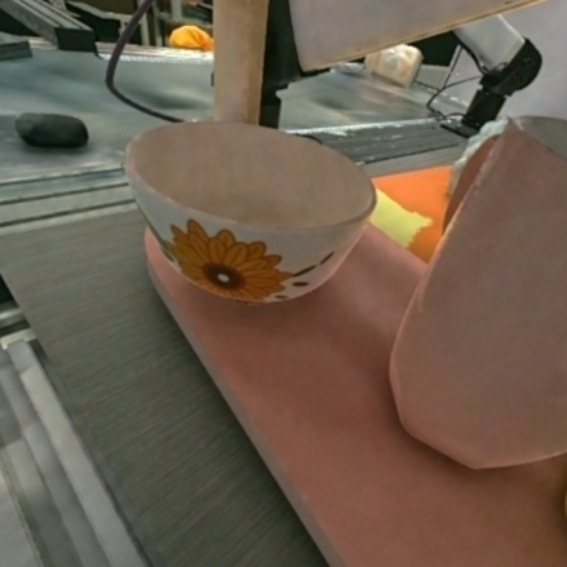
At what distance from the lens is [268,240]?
126mm

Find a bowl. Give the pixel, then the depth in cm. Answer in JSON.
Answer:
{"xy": [244, 189], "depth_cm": 22.6}

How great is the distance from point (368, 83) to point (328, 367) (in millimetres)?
1009

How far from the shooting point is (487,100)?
72.0 cm

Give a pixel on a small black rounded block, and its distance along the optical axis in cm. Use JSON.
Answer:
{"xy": [35, 132], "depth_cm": 35.0}

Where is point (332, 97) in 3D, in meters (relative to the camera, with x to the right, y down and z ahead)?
(0.109, -0.365, 0.772)

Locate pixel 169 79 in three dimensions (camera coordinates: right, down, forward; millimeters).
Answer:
(-187, -325, 645)

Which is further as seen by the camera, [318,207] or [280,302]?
[318,207]

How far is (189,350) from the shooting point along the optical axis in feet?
0.628

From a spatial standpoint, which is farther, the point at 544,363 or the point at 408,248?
the point at 408,248

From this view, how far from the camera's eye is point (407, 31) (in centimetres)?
27.3

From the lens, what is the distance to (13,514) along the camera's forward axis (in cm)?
14.3

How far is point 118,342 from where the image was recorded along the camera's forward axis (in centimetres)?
18.9

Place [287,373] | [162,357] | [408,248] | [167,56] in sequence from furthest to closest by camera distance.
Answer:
[167,56], [408,248], [162,357], [287,373]

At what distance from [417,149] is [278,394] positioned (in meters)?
0.560

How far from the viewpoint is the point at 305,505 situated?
106mm

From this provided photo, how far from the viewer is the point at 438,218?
15.27 inches

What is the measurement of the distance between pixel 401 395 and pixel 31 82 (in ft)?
2.009

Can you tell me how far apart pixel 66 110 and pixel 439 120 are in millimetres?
708
